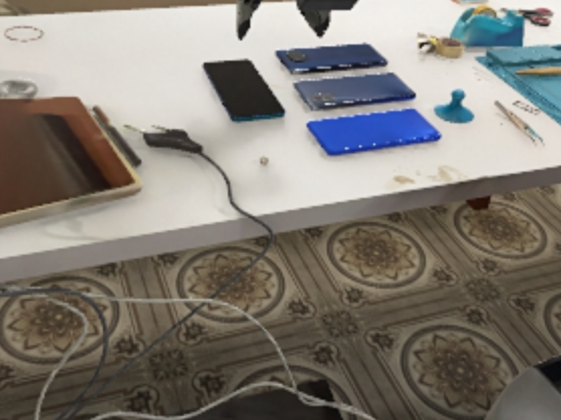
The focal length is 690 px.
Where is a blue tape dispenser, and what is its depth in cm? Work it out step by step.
Position in the image: (483, 33)
Opposite edges: (454, 24), (524, 27)
Apparent span = sqrt((524 - 454)^2 + (27 - 24)^2) = 70 px
Actual span: about 11.9 cm
Depth = focal length * actual span / apparent span = 690 * 11.9 / 70 = 117.3 cm
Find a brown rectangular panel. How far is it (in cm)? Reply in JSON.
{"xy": [51, 168], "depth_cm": 73.5}
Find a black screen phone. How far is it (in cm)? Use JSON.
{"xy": [249, 95], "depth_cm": 93.0}
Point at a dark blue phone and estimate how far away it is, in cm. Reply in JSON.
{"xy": [372, 95], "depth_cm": 95.6}
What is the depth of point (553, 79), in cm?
107.5
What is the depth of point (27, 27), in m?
1.07
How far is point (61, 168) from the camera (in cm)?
73.6
